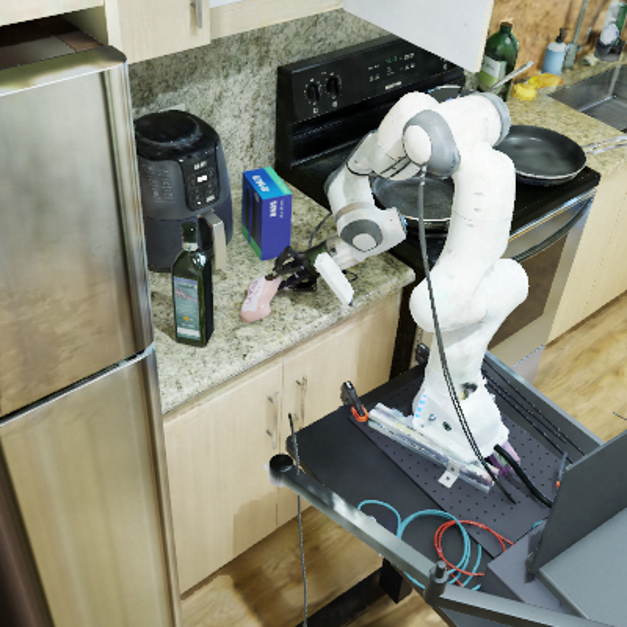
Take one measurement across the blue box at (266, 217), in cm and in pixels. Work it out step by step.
Physical span ≈ 23.3 cm
Opposite edges: (266, 168), (266, 259)
Span in pixels = 259 - 168 = 91 px
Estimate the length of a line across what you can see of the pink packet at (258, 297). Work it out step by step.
Physical span ≈ 10.7 cm
Opposite edges: (250, 322), (265, 280)
Span in pixels = √((265 - 250)² + (322 - 280)²) = 45 px
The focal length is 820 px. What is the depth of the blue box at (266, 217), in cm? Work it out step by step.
Distance from the camera = focal length × physical span / span in pixels = 820 × 23.3 / 91 = 210.0 cm
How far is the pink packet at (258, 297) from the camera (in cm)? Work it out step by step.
Distance from the camera = focal length × physical span / span in pixels = 820 × 10.7 / 45 = 195.0 cm
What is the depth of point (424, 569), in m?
0.976
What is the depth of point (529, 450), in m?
1.833
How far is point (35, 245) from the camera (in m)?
1.100
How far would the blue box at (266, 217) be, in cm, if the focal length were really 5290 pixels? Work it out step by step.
Distance from the camera = focal length × physical span / span in pixels = 5290 × 23.3 / 91 = 1354.5 cm
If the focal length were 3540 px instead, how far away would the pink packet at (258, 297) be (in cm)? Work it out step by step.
Distance from the camera = focal length × physical span / span in pixels = 3540 × 10.7 / 45 = 841.7 cm
